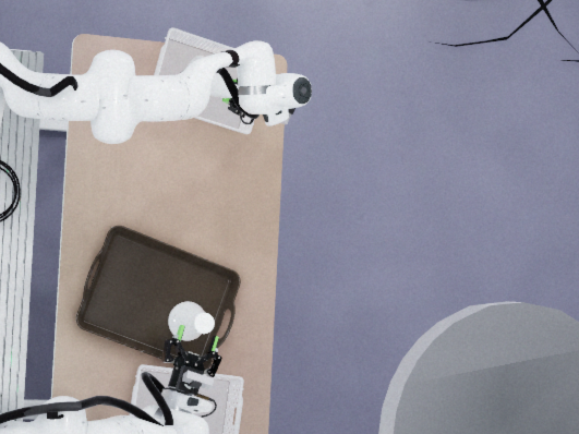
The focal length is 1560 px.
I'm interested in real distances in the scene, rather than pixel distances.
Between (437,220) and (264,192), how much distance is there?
1.278 m

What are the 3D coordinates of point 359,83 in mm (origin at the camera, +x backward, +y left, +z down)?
(-5314, -238, -455)

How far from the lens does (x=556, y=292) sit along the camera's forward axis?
18.220ft

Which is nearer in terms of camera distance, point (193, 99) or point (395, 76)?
point (193, 99)

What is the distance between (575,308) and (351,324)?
86.5cm

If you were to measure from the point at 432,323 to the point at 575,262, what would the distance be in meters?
0.602

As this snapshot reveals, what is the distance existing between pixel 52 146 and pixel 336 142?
0.966 m

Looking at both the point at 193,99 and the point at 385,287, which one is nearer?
the point at 193,99

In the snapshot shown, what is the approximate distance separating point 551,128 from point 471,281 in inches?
24.92

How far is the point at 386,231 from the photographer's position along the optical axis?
5.334 metres

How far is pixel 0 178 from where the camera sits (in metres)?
4.152

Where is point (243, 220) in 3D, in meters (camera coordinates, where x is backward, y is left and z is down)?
(-4.244, 0.124, 0.010)

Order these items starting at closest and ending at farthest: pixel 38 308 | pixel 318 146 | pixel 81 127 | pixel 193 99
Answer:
pixel 193 99
pixel 81 127
pixel 38 308
pixel 318 146

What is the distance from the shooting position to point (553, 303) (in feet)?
18.202

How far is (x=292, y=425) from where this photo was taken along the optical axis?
519.9cm

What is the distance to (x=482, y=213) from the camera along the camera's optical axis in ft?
17.918

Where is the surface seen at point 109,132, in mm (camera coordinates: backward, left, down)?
(-3713, 427, -201)

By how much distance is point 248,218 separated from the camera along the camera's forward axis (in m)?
4.248

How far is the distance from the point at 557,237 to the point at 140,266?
196.4 centimetres

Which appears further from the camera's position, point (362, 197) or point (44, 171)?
point (362, 197)

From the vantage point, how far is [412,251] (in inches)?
211.24

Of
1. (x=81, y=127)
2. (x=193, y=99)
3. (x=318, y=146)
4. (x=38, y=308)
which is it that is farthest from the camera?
(x=318, y=146)

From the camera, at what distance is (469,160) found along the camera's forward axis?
17.878 feet
